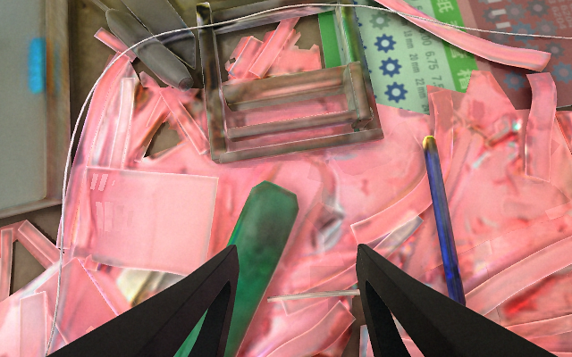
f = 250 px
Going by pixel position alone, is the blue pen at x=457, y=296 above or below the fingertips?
Below

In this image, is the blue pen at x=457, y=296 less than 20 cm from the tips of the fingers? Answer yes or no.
Yes

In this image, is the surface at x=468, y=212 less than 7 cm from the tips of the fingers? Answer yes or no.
No

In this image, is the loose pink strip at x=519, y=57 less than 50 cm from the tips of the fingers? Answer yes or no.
Yes

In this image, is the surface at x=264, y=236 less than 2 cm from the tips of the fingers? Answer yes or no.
No

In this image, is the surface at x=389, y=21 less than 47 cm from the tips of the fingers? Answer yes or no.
Yes

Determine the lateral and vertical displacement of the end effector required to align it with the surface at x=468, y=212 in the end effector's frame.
11.7 cm to the right; 1.5 cm down

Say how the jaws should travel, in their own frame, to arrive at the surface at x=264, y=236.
1.8 cm to the left; 1.6 cm down; 3.4 cm forward

